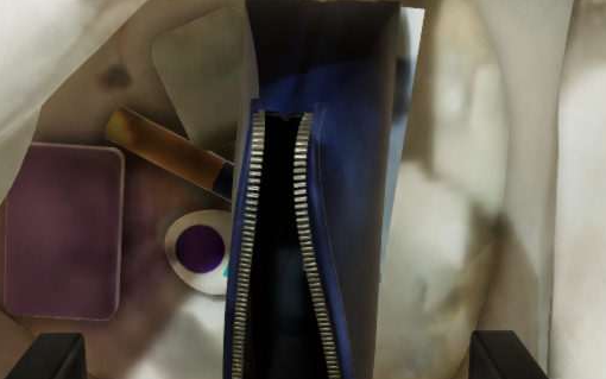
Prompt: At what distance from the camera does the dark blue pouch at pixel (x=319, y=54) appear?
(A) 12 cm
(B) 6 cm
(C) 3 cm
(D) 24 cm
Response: (D)

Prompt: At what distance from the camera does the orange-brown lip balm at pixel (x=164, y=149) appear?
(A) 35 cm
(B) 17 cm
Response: (A)

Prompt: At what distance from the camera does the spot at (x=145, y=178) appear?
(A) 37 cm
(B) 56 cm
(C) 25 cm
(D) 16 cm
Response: (A)

